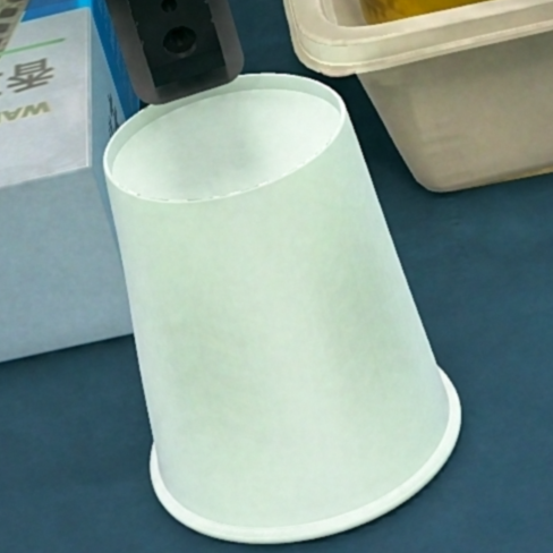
I'm checking: pixel (503, 66) further than 30in from the camera? no
I'm checking: the white paper cup at (263, 433) further than 12in from the camera? yes
I'm checking: pixel (203, 17) further than 30in from the camera? no
I'm checking: pixel (230, 220) further than 9in from the camera? yes
I'm checking: pixel (274, 178) further than 10in from the camera? yes
I'm checking: pixel (128, 415) further than 54in from the camera? no
How far away does pixel (355, 79) sit from the point where this was shot? 28.6in
Estimate depth: pixel (251, 379). 21.0in
